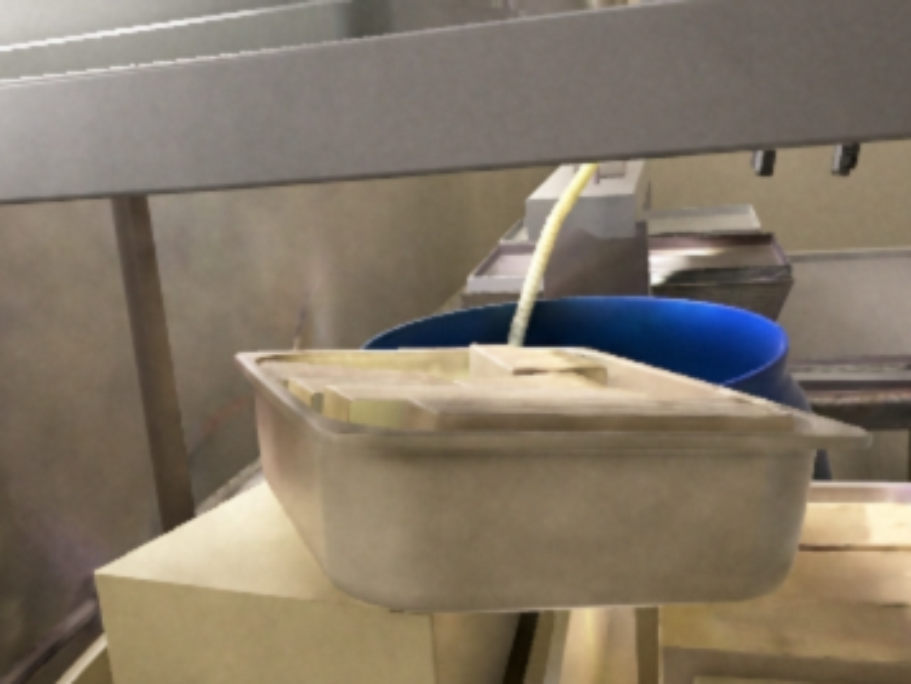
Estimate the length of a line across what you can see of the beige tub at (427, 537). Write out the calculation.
Real size ≈ 33.8 cm
Opposite edges: (265, 479), (810, 479)
Apparent size = 810 - 265 = 545 px
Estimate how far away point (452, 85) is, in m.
0.29
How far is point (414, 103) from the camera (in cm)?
29.5
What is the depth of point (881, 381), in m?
1.44
